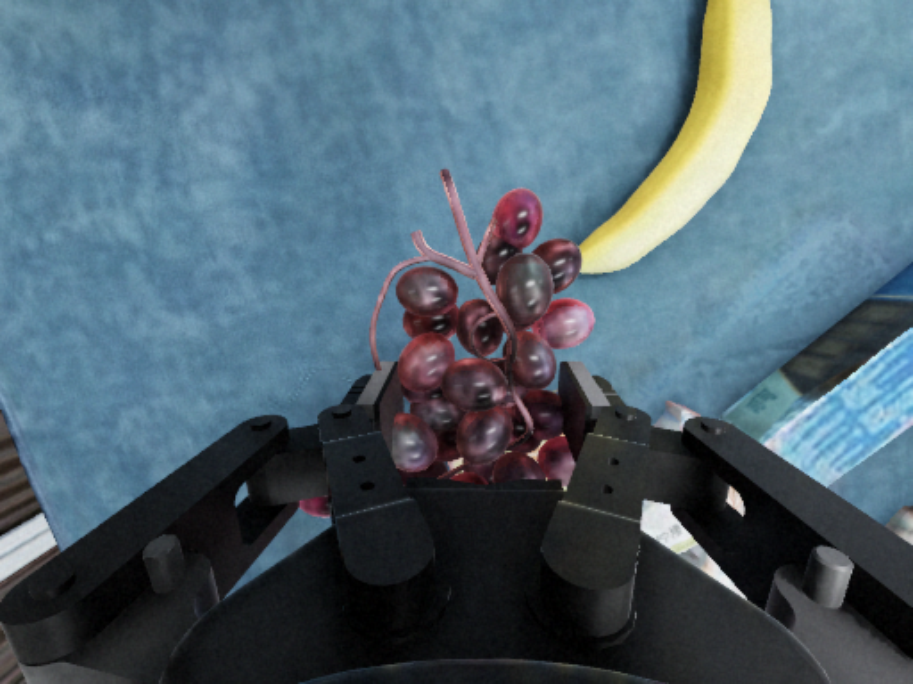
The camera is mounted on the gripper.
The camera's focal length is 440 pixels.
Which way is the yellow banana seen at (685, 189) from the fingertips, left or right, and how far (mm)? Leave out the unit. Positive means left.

-119

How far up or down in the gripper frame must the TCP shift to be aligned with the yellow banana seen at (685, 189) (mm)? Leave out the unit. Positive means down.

-68

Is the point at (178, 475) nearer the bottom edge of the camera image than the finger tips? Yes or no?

yes

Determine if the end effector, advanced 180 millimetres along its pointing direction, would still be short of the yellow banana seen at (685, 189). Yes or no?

no

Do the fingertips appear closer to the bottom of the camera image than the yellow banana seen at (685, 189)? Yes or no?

yes

